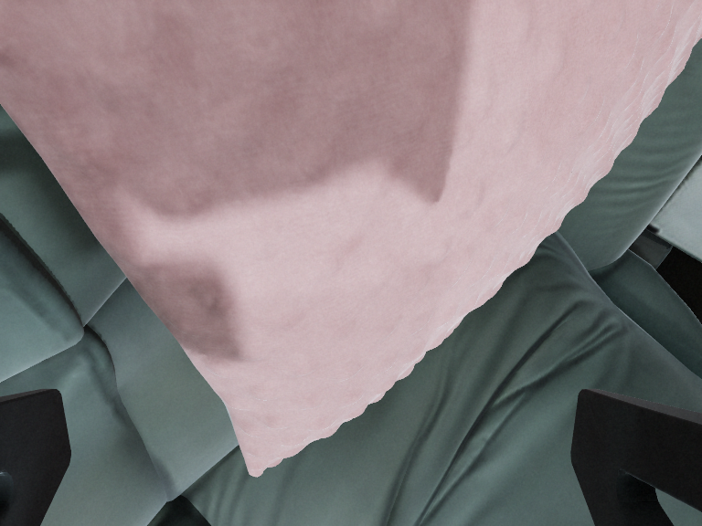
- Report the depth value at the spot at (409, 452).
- About 49.0 centimeters
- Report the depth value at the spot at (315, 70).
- About 10.1 centimeters
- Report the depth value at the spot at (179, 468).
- About 37.7 centimeters
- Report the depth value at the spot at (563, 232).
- About 69.6 centimeters
